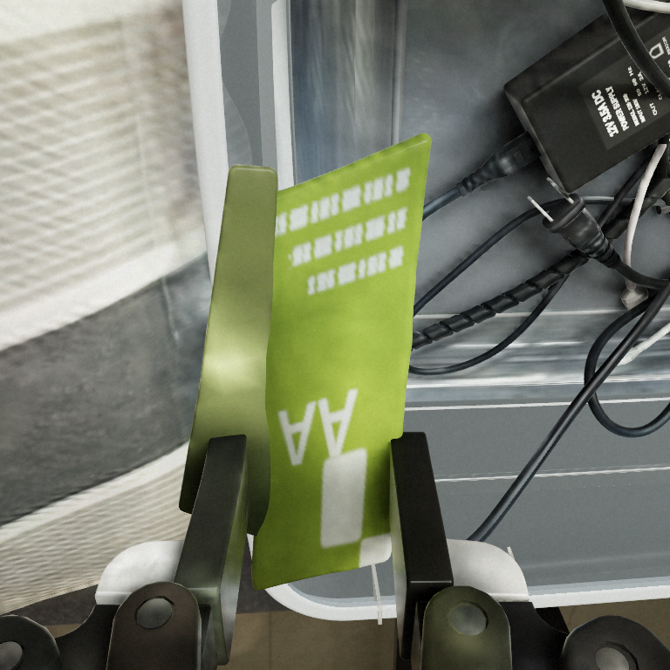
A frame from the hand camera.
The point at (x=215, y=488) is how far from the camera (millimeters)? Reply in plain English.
Relative to the camera, the point at (x=215, y=488) sits at a depth of 115 millimeters.

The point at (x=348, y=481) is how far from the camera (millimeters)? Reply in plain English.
Relative to the camera, the point at (x=348, y=481) sits at a depth of 132 millimeters.

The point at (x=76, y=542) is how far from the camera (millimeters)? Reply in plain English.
Relative to the camera, the point at (x=76, y=542) sits at a depth of 269 millimeters.

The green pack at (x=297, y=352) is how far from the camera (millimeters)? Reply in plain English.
Relative to the camera, the green pack at (x=297, y=352) sits at a depth of 121 millimeters.

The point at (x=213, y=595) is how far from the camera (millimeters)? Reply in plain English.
Relative to the camera, the point at (x=213, y=595) sits at a depth of 98 millimeters.

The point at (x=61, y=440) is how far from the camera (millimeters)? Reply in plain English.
Relative to the camera, the point at (x=61, y=440) sits at a depth of 227 millimeters.

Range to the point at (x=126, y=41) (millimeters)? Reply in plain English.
Seen from the camera, the point at (x=126, y=41) lies at a depth of 188 millimeters.

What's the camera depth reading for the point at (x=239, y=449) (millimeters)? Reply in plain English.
The depth of the point at (x=239, y=449) is 124 millimeters.

